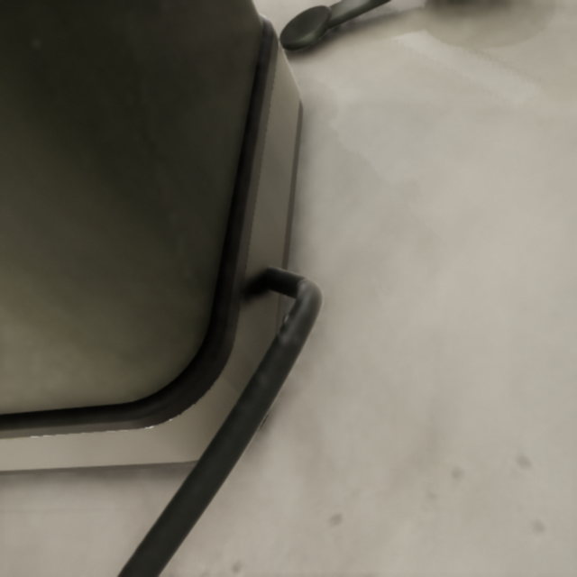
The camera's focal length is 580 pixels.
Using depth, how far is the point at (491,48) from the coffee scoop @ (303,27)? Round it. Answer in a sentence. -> The straight-line distance between the point at (491,48) and the coffee scoop @ (303,27) is 9 cm.
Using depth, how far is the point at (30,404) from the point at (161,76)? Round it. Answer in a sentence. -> The straight-line distance between the point at (30,404) and the point at (161,76) is 9 cm.
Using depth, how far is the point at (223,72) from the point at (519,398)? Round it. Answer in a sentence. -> The straight-line distance between the point at (223,72) and the point at (519,398) is 12 cm.
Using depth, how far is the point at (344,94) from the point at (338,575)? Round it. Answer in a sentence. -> The straight-line distance between the point at (344,94) and the point at (338,575) is 19 cm.
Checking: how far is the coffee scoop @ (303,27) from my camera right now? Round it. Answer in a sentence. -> The range from the camera to the coffee scoop @ (303,27) is 28 cm.
